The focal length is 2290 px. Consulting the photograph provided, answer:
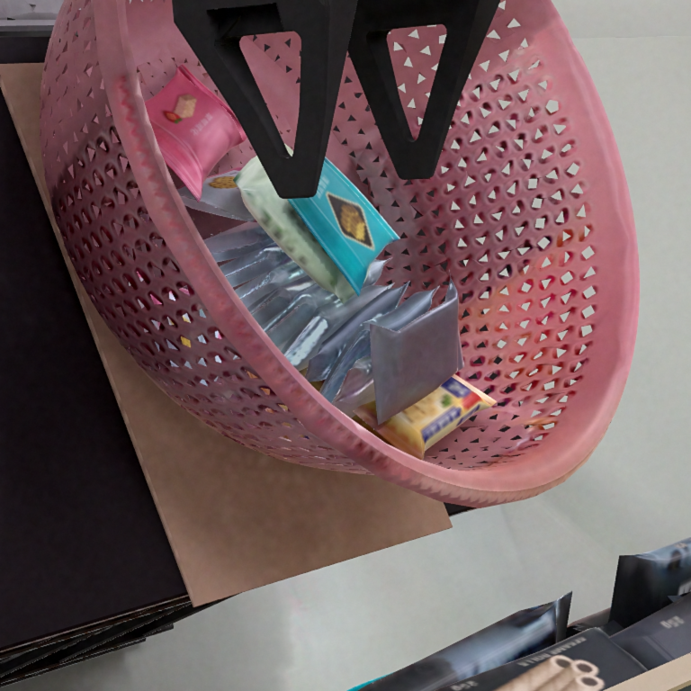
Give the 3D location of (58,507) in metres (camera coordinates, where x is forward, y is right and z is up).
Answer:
(1.092, -0.137, -0.078)

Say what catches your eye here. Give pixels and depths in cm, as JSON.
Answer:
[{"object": "teal wafer packet", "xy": [366, 228], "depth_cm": 120.5}, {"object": "yellow cracker packet", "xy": [414, 435], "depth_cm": 117.2}, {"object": "pink plastic basket", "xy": [69, 134], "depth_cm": 108.1}]

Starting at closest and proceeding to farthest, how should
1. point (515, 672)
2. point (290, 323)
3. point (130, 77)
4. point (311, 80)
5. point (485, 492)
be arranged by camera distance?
point (515, 672) < point (311, 80) < point (130, 77) < point (485, 492) < point (290, 323)

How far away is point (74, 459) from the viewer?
1112mm

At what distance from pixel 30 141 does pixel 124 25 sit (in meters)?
0.165

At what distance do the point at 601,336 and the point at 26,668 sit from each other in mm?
473

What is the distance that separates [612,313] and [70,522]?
0.343m

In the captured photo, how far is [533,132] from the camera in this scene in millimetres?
1321

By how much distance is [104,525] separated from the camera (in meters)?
1.110

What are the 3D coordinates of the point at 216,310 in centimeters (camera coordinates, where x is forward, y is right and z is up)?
(101.3, -5.7, 1.5)

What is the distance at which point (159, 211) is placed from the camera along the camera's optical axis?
3.301ft

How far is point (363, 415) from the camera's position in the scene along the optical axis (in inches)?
46.40

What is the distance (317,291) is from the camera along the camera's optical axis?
1.188m

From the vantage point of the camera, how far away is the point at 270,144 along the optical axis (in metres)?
0.818

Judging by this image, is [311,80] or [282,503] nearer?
[311,80]

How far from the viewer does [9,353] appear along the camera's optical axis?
1.107 m

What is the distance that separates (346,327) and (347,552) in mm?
126

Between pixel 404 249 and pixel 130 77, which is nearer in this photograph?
pixel 130 77
